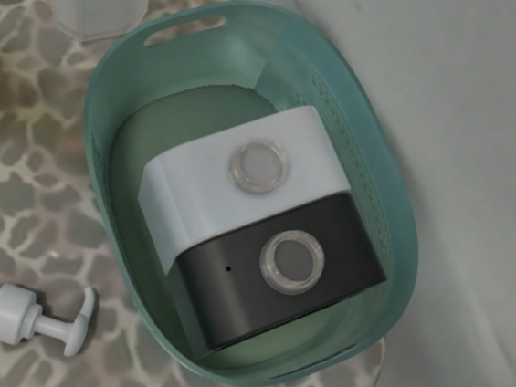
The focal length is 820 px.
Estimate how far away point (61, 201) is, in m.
0.508
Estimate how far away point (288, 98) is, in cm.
53.5
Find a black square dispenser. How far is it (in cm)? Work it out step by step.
Location: (321, 274)
Edges: (177, 309), (368, 233)
Size in the image = sqrt((368 - 177)^2 + (309 - 233)^2) = 206 px
Real size: about 11.2 cm
Distance from the camera = focal length * real size / size in the image = 820 * 11.2 / 206 = 44.6 cm
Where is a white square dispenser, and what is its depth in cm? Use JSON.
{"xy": [194, 177], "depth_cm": 41.3}
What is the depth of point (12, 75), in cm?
53.0
